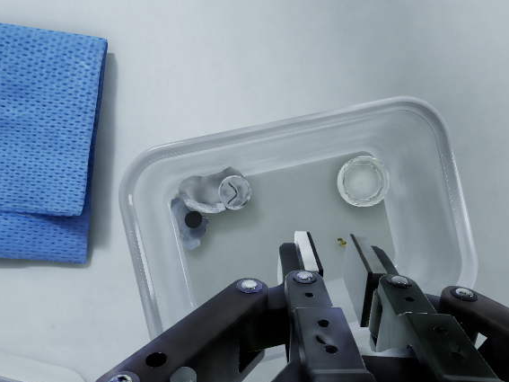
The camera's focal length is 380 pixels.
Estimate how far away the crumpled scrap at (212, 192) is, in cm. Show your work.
Real size ≈ 4.0 cm
Edges: (183, 199), (249, 185)
Size in pixels = sqrt((249 - 183)^2 + (199 - 185)^2) = 67 px
Depth = focal length * real size / size in pixels = 380 * 4.0 / 67 = 22.7 cm
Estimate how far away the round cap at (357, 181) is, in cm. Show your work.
Real size ≈ 3.3 cm
Edges: (337, 181), (389, 181)
Size in pixels = 389 - 337 = 52 px
Depth = focal length * real size / size in pixels = 380 * 3.3 / 52 = 24.1 cm
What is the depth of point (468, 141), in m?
0.26
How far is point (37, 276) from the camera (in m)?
0.23
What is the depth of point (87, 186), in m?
0.23
